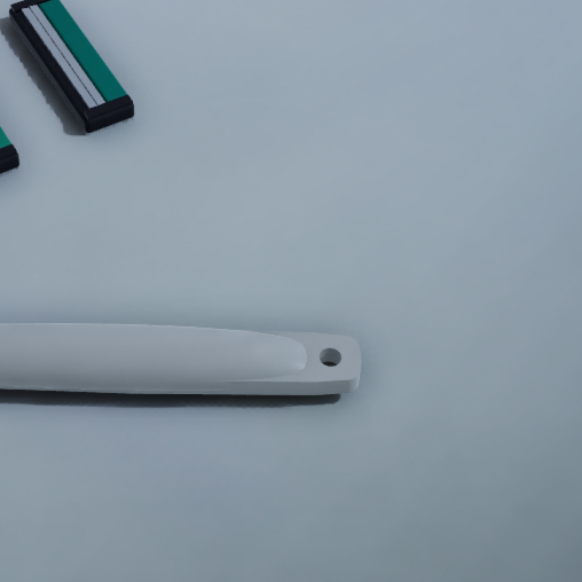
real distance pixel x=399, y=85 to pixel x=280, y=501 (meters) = 0.103
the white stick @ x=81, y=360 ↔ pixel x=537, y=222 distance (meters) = 0.095
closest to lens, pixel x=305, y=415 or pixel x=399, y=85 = pixel x=305, y=415
